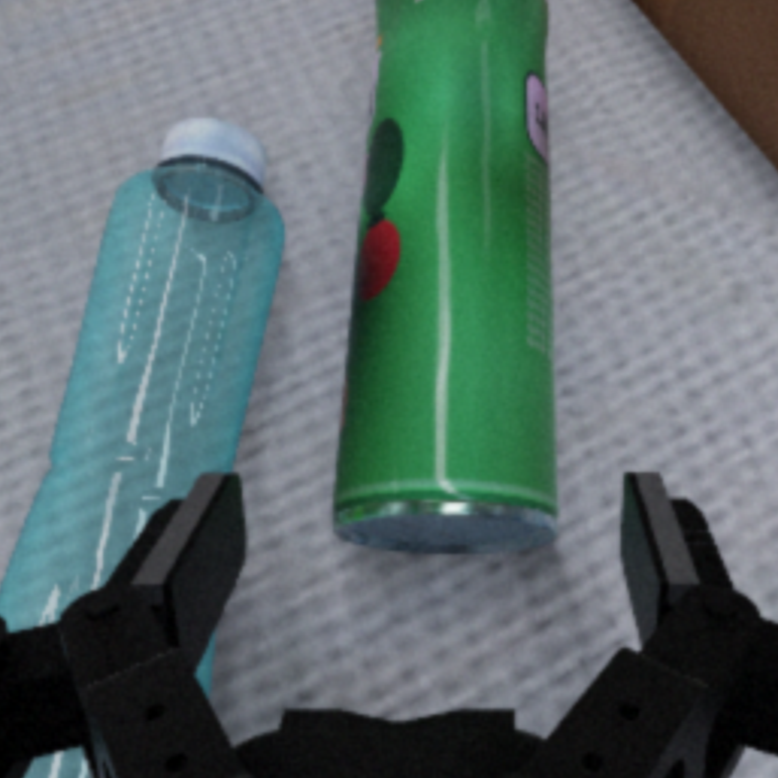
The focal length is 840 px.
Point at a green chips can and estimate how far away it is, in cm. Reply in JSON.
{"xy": [467, 25], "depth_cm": 29.4}
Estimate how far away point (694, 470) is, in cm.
28.9
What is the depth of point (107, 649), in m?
0.120
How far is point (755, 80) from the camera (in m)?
0.333
